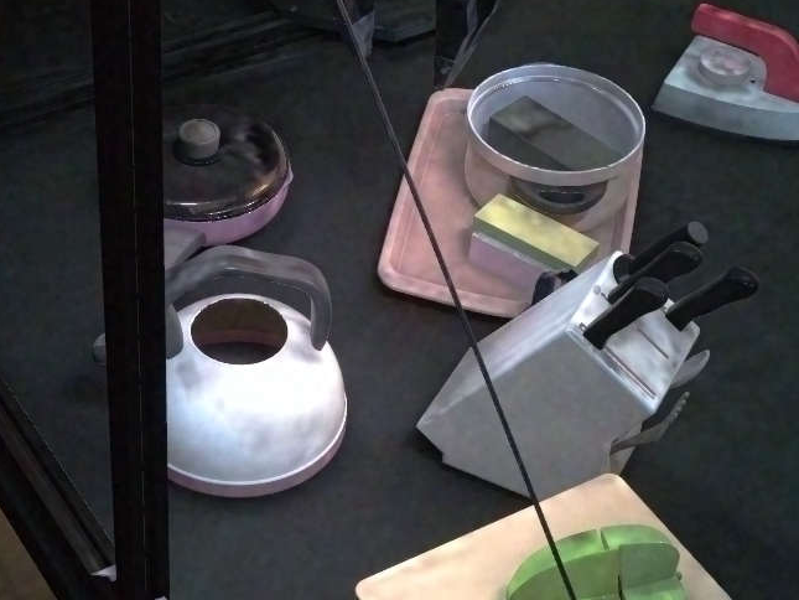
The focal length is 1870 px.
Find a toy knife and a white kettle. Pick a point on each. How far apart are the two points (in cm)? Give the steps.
Toy knife: at (658, 294), depth ~ 89.8 cm
White kettle: at (247, 350), depth ~ 110.3 cm
Offset across the image ~ 20.9 cm
Depth offset = 110.3 - 89.8 = 20.5 cm
Straight-line distance = sqrt(offset across the image**2 + depth offset**2) = sqrt(20.9**2 + 20.5**2) = 29.3 cm
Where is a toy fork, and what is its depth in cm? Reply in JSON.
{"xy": [655, 434], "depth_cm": 95.6}
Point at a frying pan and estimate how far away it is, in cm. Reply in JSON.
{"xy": [174, 233], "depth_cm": 113.8}
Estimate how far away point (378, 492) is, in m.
1.027
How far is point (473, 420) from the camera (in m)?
1.006
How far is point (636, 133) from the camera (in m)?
1.196
